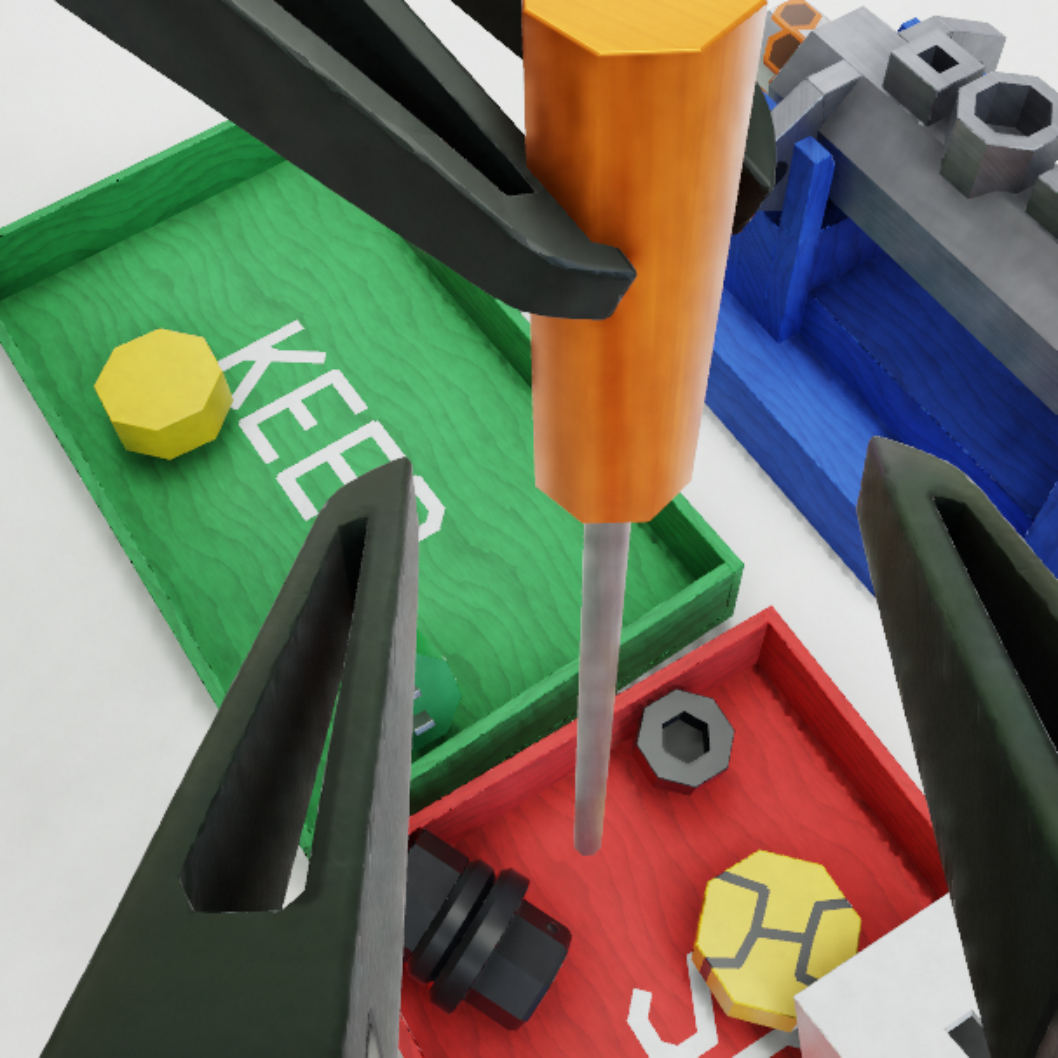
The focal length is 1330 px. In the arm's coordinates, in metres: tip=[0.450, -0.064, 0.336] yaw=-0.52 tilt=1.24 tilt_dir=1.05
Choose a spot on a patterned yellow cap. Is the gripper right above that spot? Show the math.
Patterned yellow cap: at (757, 919)
Spot straight below the gripper: (599, 1009)
Error right in the image ≈ 0.039 m
Error up in the image ≈ 0.016 m
Image right, in the arm's axes = (cos(yaw), sin(yaw)) = (cos(-0.52), sin(-0.52)) = (0.868, -0.497)
Image up, in the arm's axes = (-sin(yaw), cos(yaw)) = (0.497, 0.868)
Move = error right * image right + error up * image up = 0.039 * (0.868, -0.497) + 0.016 * (0.497, 0.868) = (0.042, -0.005) m
New position = tip + move = (0.450, -0.064) + (0.042, -0.005) = (0.492, -0.069) m
Length of the move = sqrt(0.042^2 + (-0.005)^2) = 0.042 m
Lined up (within 0.02 m)? 0.042 >= 0.02, so no
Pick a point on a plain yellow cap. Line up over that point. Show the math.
Plain yellow cap: at (176, 372)
Spot straight below the gripper: (599, 1009)
Error right in the image ≈ -0.124 m
Error up in the image ≈ 0.193 m
Image right, in the arm's axes = (cos(yaw), sin(yaw)) = (cos(-0.52), sin(-0.52)) = (0.868, -0.497)
Image up, in the arm's axes = (-sin(yaw), cos(yaw)) = (0.497, 0.868)
Move = error right * image right + error up * image up = -0.124 * (0.868, -0.497) + 0.193 * (0.497, 0.868) = (-0.012, 0.229) m
New position = tip + move = (0.450, -0.064) + (-0.012, 0.229) = (0.438, 0.165) m
Length of the move = sqrt((-0.012)^2 + 0.229^2) = 0.229 m
Lined up before moving (within 0.02 m)? 0.229 >= 0.02, so no
